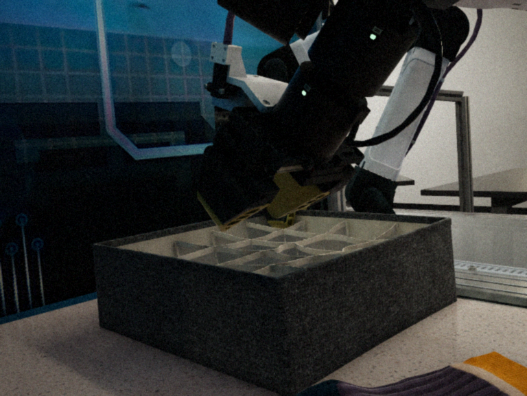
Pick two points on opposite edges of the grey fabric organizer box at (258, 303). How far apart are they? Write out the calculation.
Real size ≈ 43.0 cm
Edge pixels: (98, 315), (456, 289)
Size in pixels = √((456 - 98)² + (315 - 289)²) = 359 px
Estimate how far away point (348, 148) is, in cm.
43.3
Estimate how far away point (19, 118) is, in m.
0.775
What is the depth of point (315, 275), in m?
0.468
